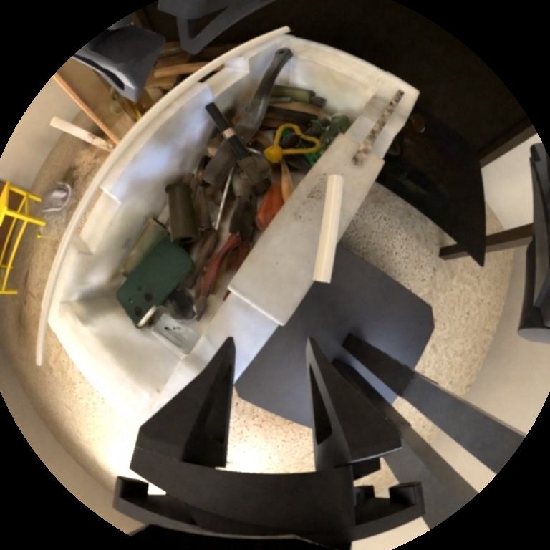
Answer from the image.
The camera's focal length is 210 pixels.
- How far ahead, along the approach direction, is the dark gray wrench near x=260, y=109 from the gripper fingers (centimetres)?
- 33.8 cm
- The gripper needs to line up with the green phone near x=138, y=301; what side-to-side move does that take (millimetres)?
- 232 mm left
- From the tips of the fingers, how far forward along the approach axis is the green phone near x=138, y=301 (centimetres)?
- 14.5 cm
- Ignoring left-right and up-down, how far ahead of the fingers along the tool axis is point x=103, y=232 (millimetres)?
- 162 mm
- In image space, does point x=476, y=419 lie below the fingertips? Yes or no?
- Yes
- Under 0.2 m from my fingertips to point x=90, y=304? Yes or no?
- No
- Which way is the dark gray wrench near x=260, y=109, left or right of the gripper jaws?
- Left
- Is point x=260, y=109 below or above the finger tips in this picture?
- Above
